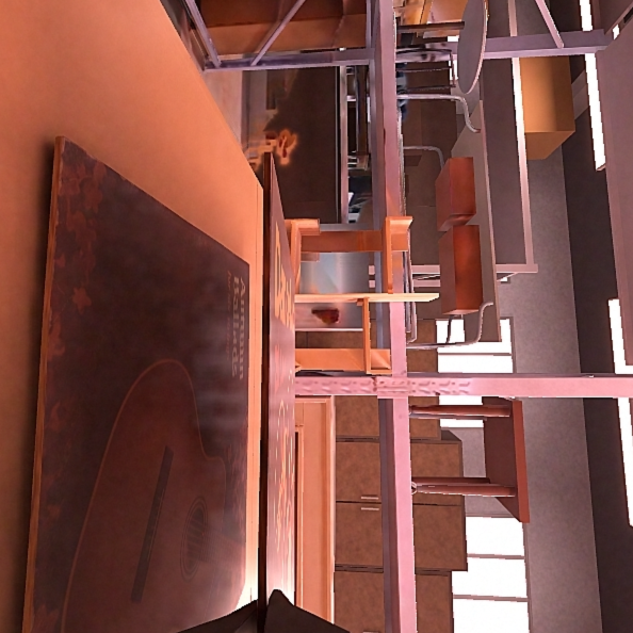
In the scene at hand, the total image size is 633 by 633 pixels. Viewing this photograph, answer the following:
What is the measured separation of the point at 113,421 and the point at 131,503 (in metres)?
0.045

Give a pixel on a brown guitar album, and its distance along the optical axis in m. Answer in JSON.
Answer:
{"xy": [122, 329], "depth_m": 0.194}

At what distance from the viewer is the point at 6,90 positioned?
132 millimetres

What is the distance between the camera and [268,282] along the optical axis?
0.144 metres

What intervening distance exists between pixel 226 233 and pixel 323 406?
1393 millimetres

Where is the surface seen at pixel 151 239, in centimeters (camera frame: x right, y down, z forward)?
(-8.6, -4.1, 22.2)

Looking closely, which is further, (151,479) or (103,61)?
(151,479)

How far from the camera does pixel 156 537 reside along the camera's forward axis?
23.6 centimetres

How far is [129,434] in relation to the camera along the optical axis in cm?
20.4

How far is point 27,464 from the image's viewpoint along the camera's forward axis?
149 mm

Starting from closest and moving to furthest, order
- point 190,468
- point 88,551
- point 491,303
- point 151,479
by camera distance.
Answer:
1. point 88,551
2. point 151,479
3. point 190,468
4. point 491,303

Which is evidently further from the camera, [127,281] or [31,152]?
[127,281]

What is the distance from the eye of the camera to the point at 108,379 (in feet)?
0.604

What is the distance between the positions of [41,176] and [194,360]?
16.2 cm

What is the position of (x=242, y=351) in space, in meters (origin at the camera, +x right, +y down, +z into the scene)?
(-0.073, 0.032, 0.426)

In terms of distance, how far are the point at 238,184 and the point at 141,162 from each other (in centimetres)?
21.7

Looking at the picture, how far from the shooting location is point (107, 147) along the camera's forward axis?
19.1cm

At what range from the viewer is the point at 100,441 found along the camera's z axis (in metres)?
0.180
